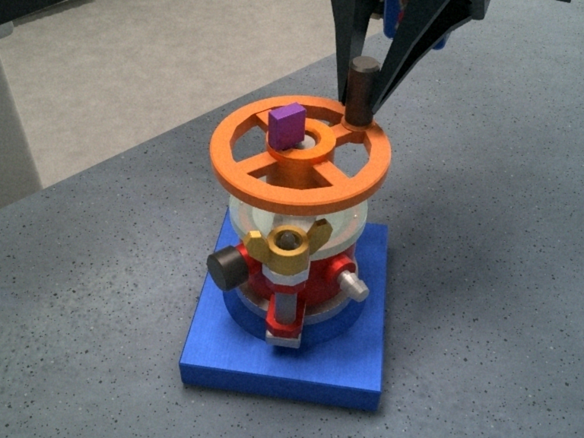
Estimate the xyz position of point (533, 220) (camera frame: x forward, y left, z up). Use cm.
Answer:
(49.8, -19.3, -0.2)

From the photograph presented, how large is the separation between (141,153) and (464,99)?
12.72 inches

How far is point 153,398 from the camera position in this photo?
37.4cm

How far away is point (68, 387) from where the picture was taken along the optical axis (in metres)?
0.378

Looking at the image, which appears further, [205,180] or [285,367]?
[205,180]

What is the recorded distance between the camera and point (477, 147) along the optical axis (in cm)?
56.7

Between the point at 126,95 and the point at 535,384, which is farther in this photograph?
the point at 126,95

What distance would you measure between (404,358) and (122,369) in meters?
0.180

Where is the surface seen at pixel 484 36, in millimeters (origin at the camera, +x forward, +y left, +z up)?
(722, -224, 211)

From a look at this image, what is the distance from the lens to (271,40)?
2235 millimetres

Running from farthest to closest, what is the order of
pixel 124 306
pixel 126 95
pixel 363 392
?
pixel 126 95 → pixel 124 306 → pixel 363 392

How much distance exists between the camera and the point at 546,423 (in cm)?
37.1

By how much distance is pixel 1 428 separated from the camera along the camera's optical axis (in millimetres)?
357

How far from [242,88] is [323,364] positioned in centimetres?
171.9

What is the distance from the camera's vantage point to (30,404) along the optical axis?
0.369 metres

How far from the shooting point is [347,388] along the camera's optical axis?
0.357 metres

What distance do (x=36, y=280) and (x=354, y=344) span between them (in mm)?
232
